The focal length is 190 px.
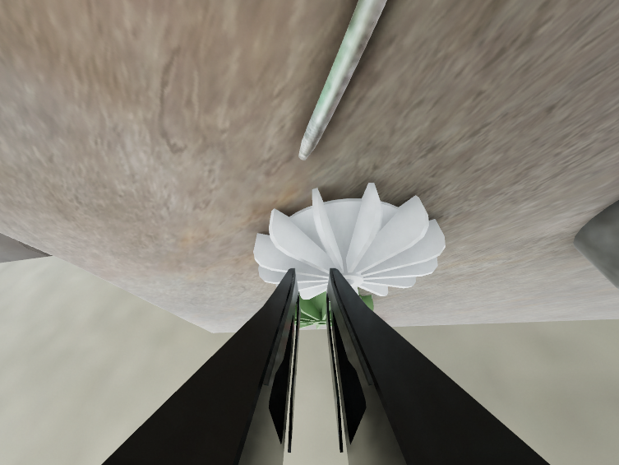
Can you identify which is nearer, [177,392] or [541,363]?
[177,392]

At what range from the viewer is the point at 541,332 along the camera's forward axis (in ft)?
2.96

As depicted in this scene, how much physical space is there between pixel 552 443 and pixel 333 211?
138.0cm

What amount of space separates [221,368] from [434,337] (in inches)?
49.85

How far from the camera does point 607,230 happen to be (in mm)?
90

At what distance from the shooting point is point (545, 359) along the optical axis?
84.6 centimetres

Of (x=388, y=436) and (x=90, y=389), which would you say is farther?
(x=90, y=389)

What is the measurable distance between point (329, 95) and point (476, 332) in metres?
1.36

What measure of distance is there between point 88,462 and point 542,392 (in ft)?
7.18

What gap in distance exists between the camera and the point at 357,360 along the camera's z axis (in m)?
0.04

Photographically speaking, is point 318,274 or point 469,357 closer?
point 318,274

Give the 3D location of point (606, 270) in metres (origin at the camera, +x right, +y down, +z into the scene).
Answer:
(0.158, 0.021, 0.099)

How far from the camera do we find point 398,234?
0.275 ft

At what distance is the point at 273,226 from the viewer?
83 millimetres

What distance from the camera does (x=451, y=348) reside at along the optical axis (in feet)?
3.06

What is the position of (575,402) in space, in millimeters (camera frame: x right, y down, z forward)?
(1085, 692, 759)

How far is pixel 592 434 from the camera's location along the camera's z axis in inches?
27.81
